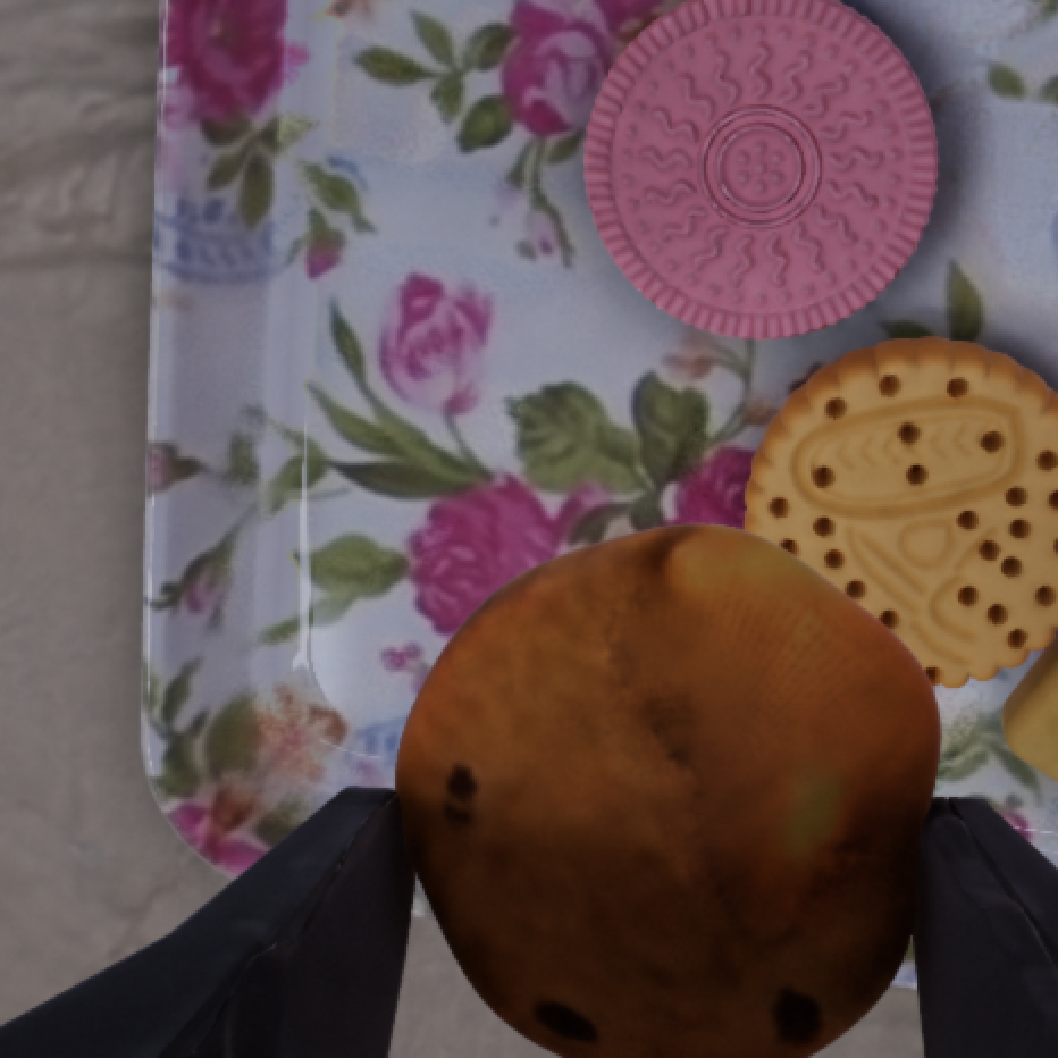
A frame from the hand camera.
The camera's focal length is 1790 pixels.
1. Can you tell how far the pink round cookie seen at [741, 166] is from the camera? Reply in plain English.
It's about 0.230m away.
2. is the pink round cookie seen at [741, 166] thinner than 0.02m across
no
